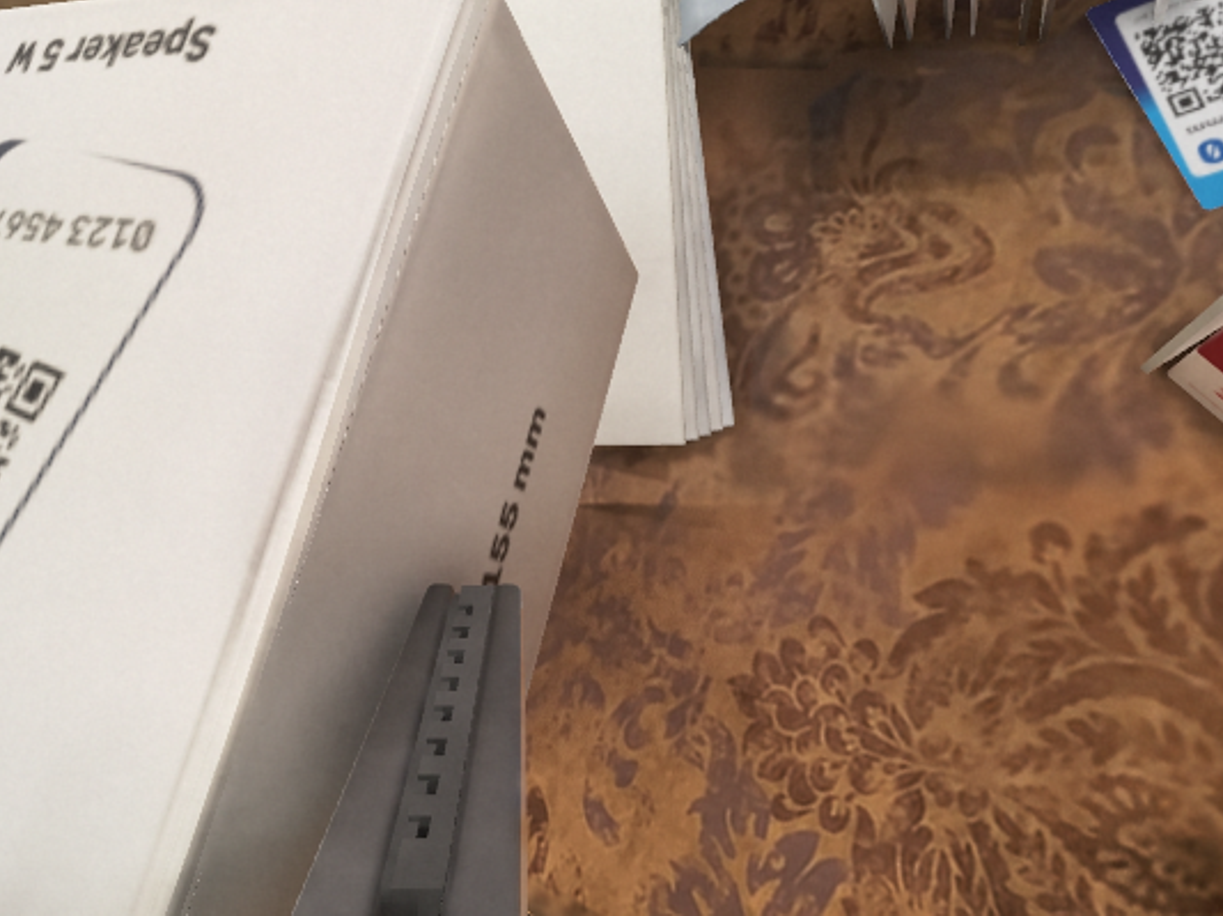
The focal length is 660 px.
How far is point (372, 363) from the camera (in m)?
0.069
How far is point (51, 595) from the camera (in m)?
0.072
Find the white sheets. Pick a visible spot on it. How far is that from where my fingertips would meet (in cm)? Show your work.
Where the fingertips would meet: pixel (478, 658), depth ≈ 8.9 cm
White sheets: pixel (707, 272), depth ≈ 24.2 cm
Ahead = object depth − fingertip depth = 24.2 − 8.9 = 15.3 cm
Right of the fingertips ≈ 6.3 cm
Down from the fingertips ≈ -9.5 cm
Straight-line distance = √(ahead² + right² + down²) = √(15.3² + 6.3² + (-9.5)²) = 19.1 cm
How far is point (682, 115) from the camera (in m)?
0.227
